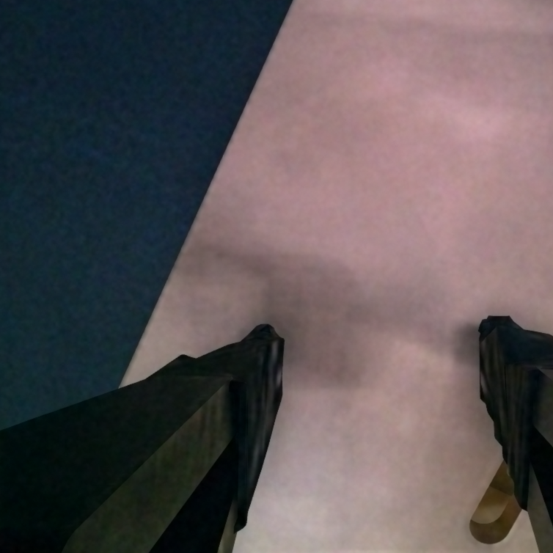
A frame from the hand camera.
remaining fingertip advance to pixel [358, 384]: 6 mm.
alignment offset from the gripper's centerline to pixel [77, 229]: Left 97 mm, then down 36 mm.
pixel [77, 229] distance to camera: 250 mm.
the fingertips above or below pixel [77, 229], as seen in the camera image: Below.
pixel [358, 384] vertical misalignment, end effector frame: Down 14 mm.
